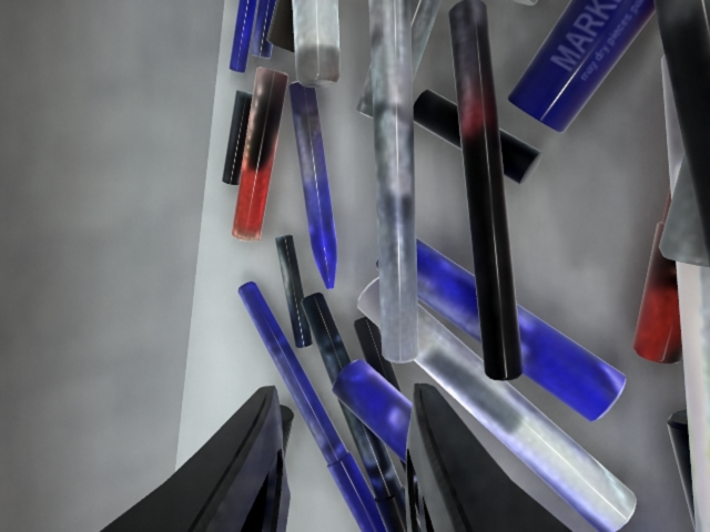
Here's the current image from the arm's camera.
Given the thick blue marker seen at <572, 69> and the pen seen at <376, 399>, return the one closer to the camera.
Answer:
thick blue marker
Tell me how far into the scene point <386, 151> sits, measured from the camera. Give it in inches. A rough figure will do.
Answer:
6
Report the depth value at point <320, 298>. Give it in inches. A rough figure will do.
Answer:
8
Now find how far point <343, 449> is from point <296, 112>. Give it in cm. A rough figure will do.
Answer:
14
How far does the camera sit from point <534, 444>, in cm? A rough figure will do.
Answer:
15
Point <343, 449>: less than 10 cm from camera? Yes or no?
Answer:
No
